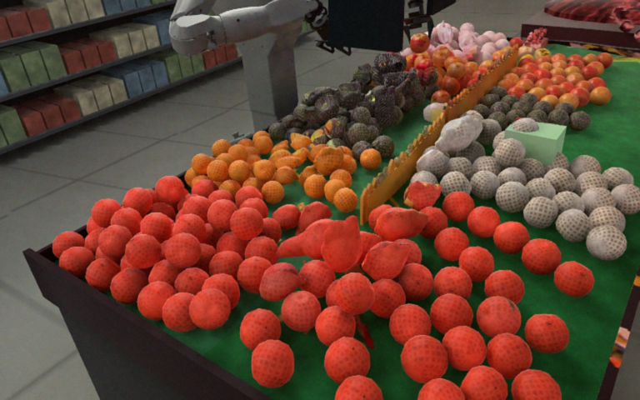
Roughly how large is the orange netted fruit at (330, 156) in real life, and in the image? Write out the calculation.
Real size ≈ 9.3 cm
Edges: (318, 170), (339, 148)
Size in pixels = √((339 - 318)² + (170 - 148)²) = 30 px
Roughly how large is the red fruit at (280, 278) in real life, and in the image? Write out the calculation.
Real size ≈ 9.4 cm
Edges: (260, 295), (295, 268)
Size in pixels = √((295 - 260)² + (295 - 268)²) = 44 px
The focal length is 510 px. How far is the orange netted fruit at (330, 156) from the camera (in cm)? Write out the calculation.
Distance from the camera = focal length · real size / size in pixels = 510 · 9.3 / 30 = 158.1 cm
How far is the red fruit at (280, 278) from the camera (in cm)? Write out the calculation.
Distance from the camera = focal length · real size / size in pixels = 510 · 9.4 / 44 = 109.0 cm
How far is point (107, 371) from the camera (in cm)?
146.9
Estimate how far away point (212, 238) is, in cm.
129.9
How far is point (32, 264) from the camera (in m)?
1.351
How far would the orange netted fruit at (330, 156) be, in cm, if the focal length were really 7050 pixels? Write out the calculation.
Distance from the camera = focal length · real size / size in pixels = 7050 · 9.3 / 30 = 2185.5 cm
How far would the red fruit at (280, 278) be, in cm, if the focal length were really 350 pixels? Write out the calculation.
Distance from the camera = focal length · real size / size in pixels = 350 · 9.4 / 44 = 74.8 cm
